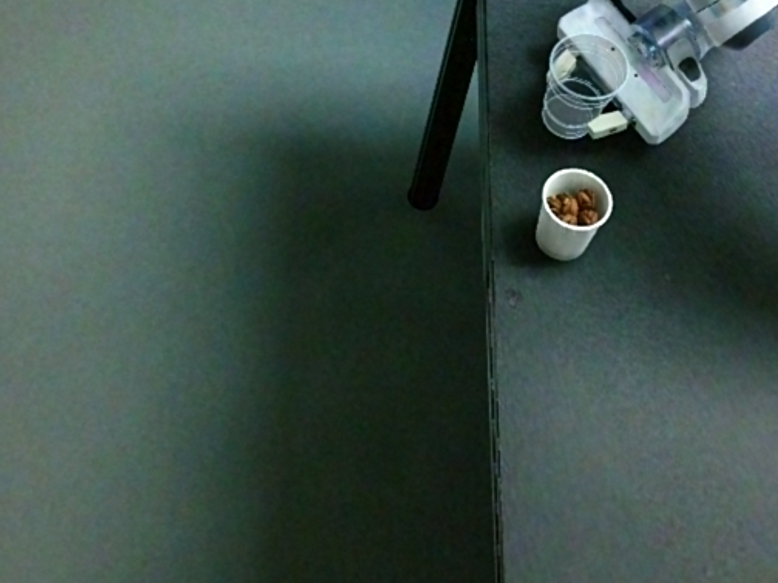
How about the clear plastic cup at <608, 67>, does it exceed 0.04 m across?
Yes.
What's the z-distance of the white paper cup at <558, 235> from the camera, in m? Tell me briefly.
Close to 1.9 m.
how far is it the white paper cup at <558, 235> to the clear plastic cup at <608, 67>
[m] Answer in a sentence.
The distance is about 0.2 m.
